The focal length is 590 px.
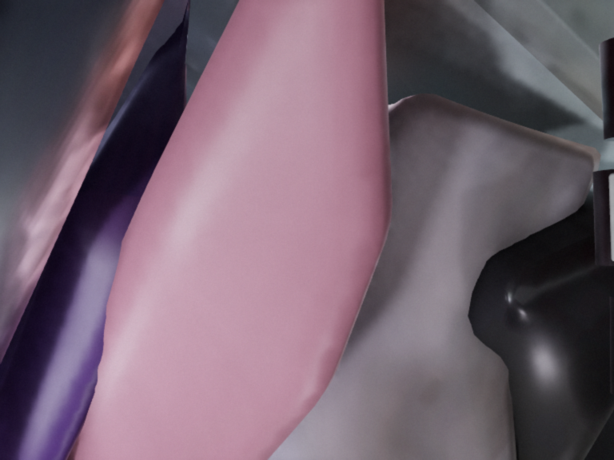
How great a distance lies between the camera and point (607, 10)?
0.230 m

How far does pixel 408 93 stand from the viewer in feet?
1.121

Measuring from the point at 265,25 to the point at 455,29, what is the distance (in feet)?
0.469

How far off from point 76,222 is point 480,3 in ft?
0.569

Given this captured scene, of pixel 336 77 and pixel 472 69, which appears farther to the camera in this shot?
pixel 472 69

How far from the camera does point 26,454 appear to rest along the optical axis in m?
0.191

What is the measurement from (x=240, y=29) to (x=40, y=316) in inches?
4.26

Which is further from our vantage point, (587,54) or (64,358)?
(587,54)

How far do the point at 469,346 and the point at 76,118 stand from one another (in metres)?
0.170

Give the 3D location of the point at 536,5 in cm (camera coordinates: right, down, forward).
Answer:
(8.5, -8.3, 22.0)

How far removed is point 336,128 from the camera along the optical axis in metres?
0.150

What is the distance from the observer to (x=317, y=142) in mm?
151

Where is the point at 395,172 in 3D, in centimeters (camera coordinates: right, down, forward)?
(3.2, -2.1, 21.7)

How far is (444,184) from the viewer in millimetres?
224

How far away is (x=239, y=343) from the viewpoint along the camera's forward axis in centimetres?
17.1

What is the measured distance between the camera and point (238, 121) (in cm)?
15.1

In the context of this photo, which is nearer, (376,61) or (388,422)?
(376,61)

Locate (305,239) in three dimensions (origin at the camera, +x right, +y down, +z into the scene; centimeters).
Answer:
(-0.1, 0.3, 16.0)

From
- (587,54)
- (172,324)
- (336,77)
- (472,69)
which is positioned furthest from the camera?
(472,69)

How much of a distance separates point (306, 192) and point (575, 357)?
15.0cm

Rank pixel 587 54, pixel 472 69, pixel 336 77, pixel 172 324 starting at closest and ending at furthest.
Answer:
1. pixel 336 77
2. pixel 172 324
3. pixel 587 54
4. pixel 472 69

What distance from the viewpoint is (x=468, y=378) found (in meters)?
0.241
